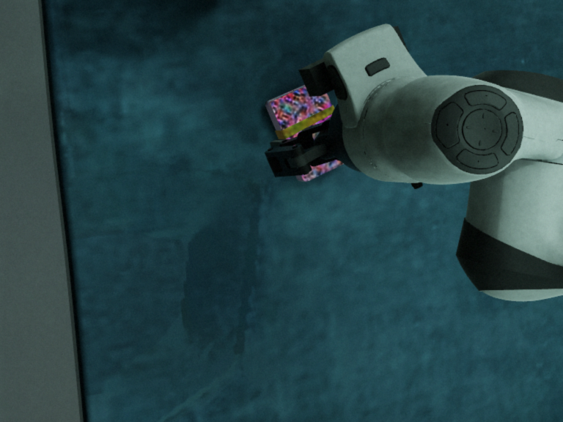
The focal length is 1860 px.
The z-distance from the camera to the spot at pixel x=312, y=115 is 175 cm.
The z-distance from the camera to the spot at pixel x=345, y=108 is 156 cm.
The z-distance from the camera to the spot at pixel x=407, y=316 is 181 cm.
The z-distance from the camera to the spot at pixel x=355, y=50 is 155 cm.
